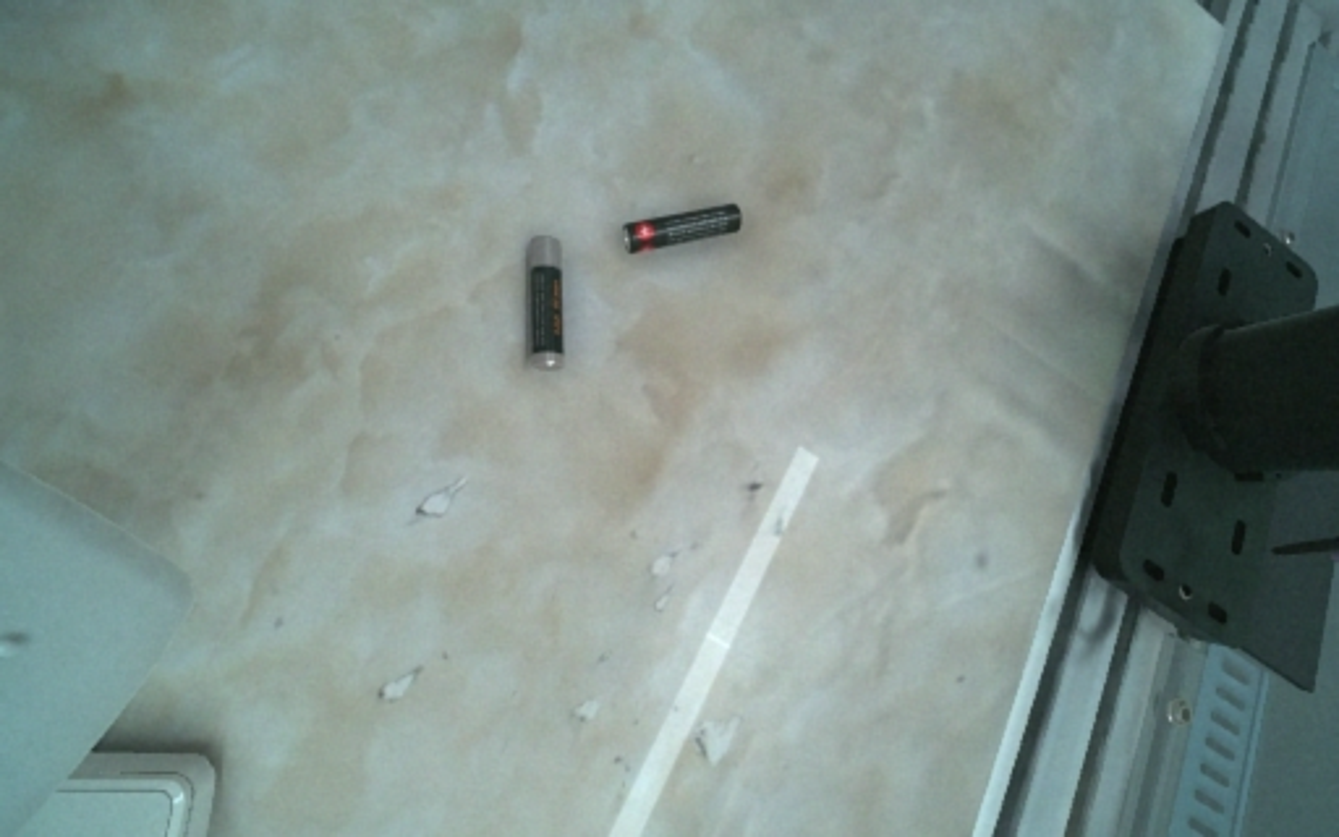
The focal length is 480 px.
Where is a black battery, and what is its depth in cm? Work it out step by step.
Position in the image: (662, 239)
Edges: (622, 240), (742, 216)
Apparent span = sqrt((742 - 622)**2 + (240 - 216)**2) = 122 px
True span ~ 4.5 cm
Depth = focal length * true span / apparent span = 480 * 4.5 / 122 = 17.7 cm
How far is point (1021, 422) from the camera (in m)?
0.20
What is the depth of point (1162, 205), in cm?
24.1
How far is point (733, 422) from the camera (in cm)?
17.0
